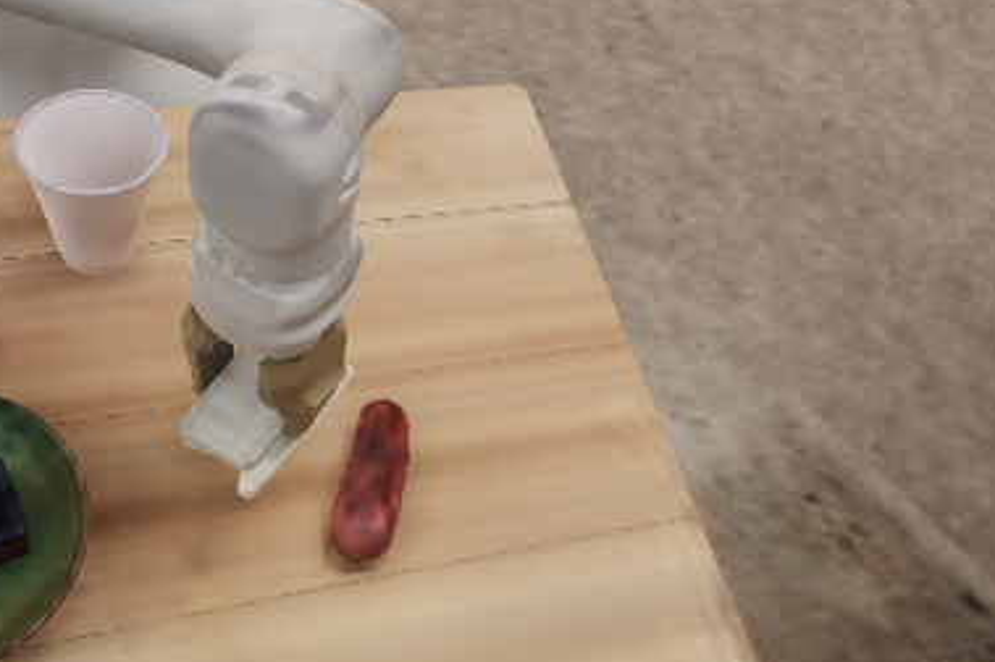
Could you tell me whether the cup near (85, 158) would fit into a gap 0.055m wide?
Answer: no
